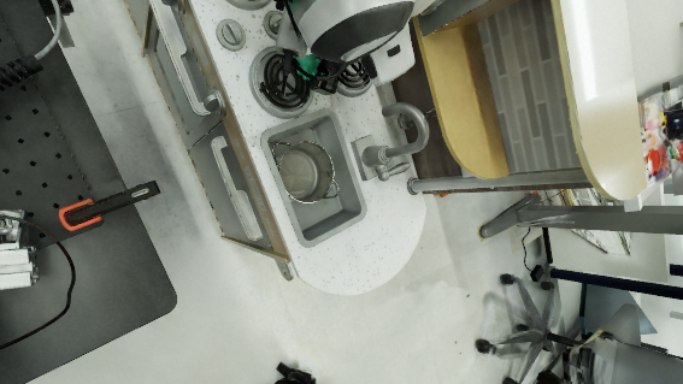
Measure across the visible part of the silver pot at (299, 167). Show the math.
Physical size ≈ 13.0 cm
Opposite edges: (298, 142), (313, 203)
Size in the image = √((313 − 298)² + (203 − 142)²) = 63 px
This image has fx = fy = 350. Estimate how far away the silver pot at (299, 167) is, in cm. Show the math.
Distance from the camera = focal length × physical size ÷ size in the image = 350 × 13.0 ÷ 63 = 72.2 cm
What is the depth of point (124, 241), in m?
0.436
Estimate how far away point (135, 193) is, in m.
0.398
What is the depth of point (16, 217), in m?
0.371
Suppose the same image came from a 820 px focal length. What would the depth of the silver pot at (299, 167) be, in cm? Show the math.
Distance from the camera = focal length × physical size ÷ size in the image = 820 × 13.0 ÷ 63 = 169.2 cm
